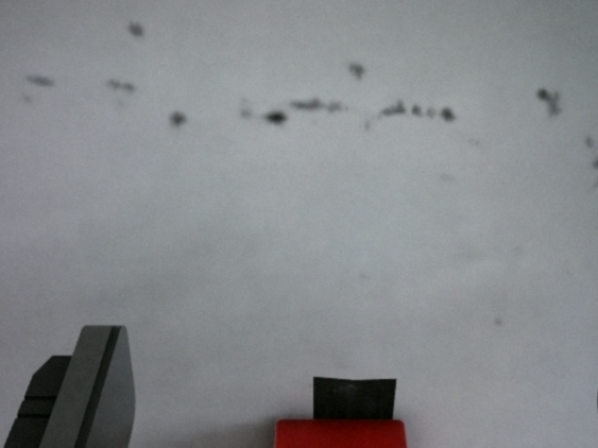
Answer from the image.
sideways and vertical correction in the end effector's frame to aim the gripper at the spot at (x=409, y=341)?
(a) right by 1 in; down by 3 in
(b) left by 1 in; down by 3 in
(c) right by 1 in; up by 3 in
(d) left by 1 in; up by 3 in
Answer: (a)
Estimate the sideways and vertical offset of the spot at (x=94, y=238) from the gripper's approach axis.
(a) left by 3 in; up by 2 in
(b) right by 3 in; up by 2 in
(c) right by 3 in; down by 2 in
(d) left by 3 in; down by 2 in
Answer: (d)
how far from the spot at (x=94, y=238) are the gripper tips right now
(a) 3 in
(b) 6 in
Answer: (b)
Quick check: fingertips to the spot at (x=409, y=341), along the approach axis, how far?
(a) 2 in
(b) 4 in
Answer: (b)
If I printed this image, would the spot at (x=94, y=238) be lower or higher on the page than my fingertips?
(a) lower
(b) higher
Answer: (b)
